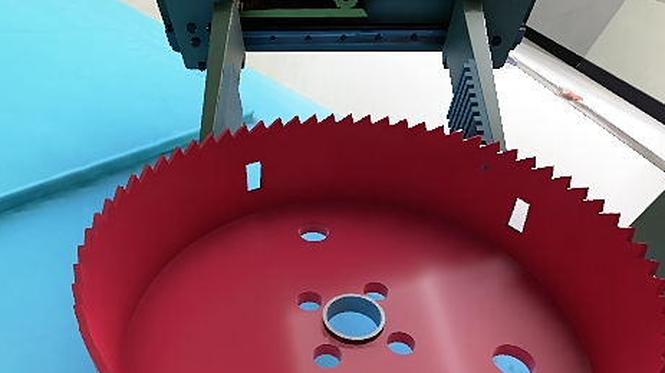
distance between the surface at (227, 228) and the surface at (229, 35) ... 7.2 centimeters
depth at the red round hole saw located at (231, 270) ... 12.9 centimeters
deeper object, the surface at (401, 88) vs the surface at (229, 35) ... the surface at (401, 88)
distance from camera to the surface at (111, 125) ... 26.0 centimeters
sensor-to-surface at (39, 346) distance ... 14.3 centimeters
